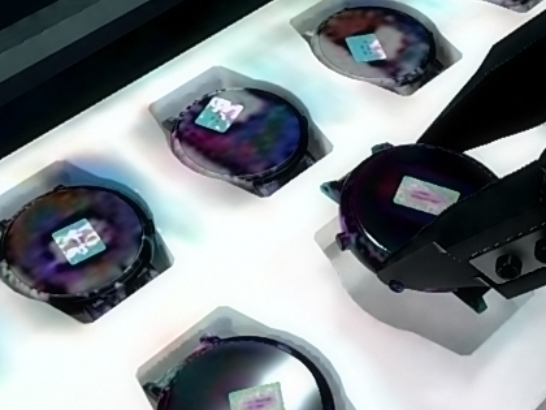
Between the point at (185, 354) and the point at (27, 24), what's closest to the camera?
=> the point at (185, 354)
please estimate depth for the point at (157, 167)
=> 26.9 centimetres
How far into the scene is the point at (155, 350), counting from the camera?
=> 22.6 centimetres
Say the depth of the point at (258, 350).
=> 22.8 centimetres
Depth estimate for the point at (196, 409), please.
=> 21.7 centimetres
